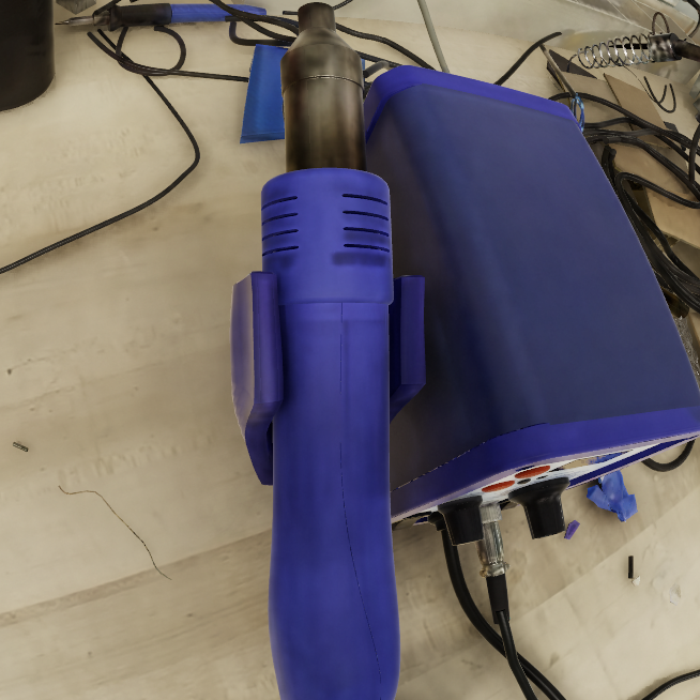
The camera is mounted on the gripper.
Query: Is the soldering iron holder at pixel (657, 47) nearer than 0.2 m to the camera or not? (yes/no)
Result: No
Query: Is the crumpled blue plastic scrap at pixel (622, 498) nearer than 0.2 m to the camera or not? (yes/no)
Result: No
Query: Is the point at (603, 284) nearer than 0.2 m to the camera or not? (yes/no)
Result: Yes
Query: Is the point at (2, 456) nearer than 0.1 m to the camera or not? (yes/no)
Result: No
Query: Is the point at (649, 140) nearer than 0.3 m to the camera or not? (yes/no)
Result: No
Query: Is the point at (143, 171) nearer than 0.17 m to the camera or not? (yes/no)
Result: No
